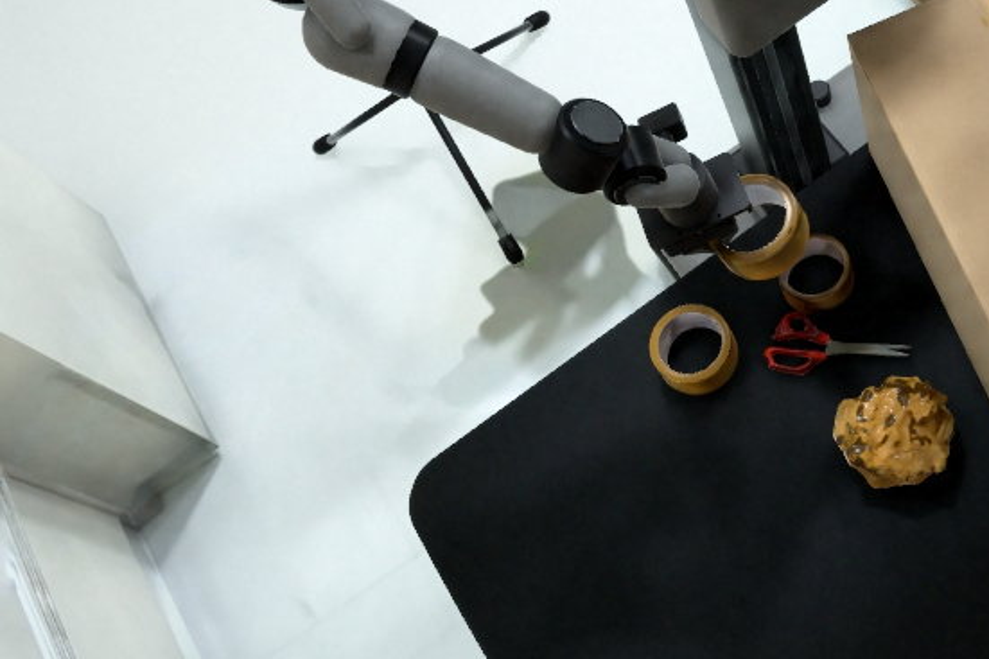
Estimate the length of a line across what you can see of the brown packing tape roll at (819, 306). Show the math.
True span ≈ 8.7 cm
Opposite edges: (796, 308), (843, 248)
Span in pixels = sqrt((843 - 796)^2 + (308 - 248)^2) = 76 px
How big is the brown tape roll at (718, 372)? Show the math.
True span ≈ 10.5 cm
Opposite edges: (673, 309), (714, 391)
Span in pixels = sqrt((714 - 673)^2 + (391 - 309)^2) = 92 px
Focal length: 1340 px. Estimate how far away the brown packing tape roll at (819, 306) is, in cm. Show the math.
Depth = focal length * true span / span in pixels = 1340 * 8.7 / 76 = 153.4 cm
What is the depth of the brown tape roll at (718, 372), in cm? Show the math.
Depth = focal length * true span / span in pixels = 1340 * 10.5 / 92 = 152.9 cm
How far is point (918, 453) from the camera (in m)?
1.39
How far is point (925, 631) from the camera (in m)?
1.37
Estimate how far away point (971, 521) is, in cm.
140.0
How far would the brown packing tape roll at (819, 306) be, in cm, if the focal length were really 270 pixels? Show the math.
Depth = focal length * true span / span in pixels = 270 * 8.7 / 76 = 30.9 cm
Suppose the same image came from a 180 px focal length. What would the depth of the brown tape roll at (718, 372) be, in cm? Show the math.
Depth = focal length * true span / span in pixels = 180 * 10.5 / 92 = 20.5 cm
